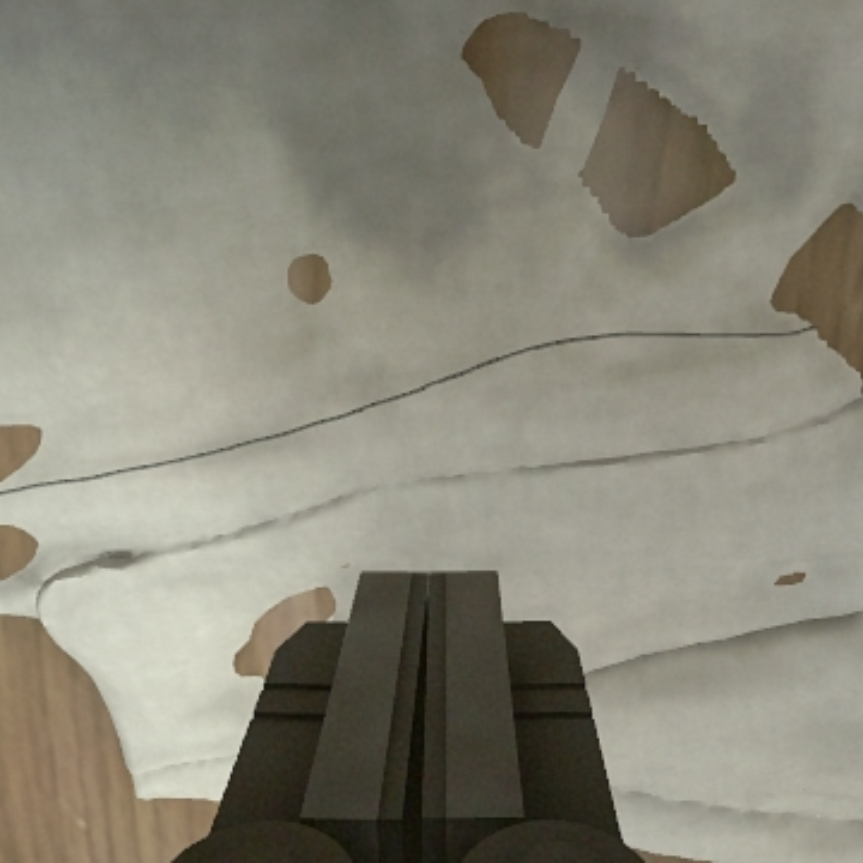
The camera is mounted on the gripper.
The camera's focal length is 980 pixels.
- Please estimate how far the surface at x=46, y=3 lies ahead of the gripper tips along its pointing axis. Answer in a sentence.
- For the fingertips to be even with the surface at x=46, y=3, the arm must advance 0.066 metres.
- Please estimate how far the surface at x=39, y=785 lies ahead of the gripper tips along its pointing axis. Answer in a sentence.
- For the fingertips to be even with the surface at x=39, y=785, the arm must advance 0.073 metres.
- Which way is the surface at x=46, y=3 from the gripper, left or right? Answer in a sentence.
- The surface at x=46, y=3 is positioned to the gripper's left.
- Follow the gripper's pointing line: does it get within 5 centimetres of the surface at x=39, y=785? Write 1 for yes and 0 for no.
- 0
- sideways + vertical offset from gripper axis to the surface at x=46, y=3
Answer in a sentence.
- Aligning the claw with the surface at x=46, y=3 in the gripper's frame takes 0.054 metres to the left and 0.066 metres up.
